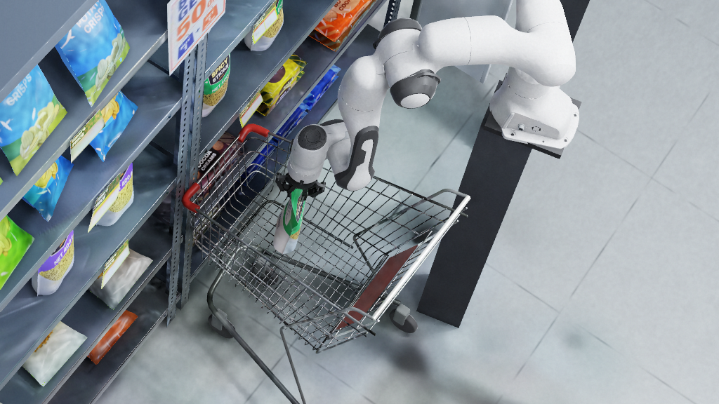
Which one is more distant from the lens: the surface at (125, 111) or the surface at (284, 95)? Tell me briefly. The surface at (284, 95).
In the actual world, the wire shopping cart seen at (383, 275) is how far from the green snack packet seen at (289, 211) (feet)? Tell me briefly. Roughly 1.0 ft.
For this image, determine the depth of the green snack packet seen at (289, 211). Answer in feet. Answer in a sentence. I'd say 14.8 ft.
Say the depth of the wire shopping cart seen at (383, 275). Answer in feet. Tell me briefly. 15.0 ft.
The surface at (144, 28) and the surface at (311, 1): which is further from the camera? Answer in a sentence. The surface at (311, 1) is farther.
